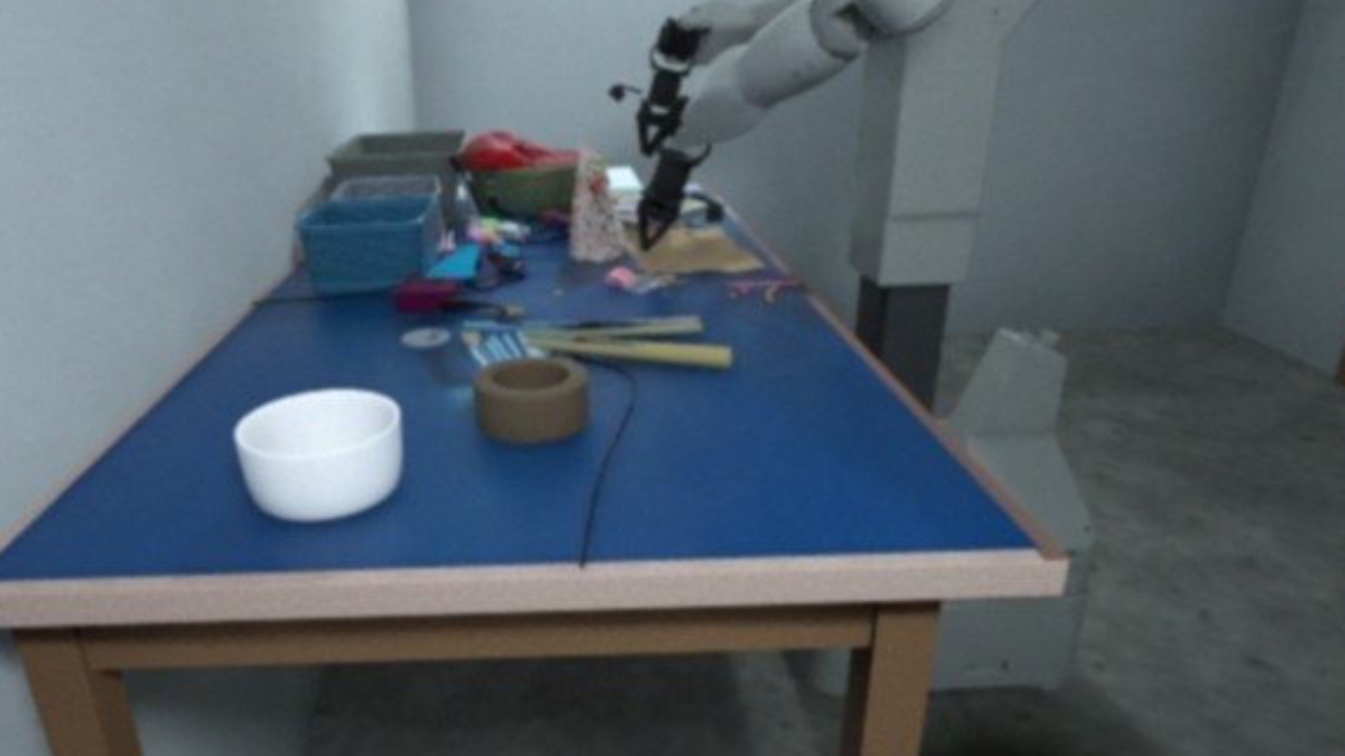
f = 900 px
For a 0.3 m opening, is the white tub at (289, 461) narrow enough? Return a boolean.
true
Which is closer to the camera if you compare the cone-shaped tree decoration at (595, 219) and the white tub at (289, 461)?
the white tub
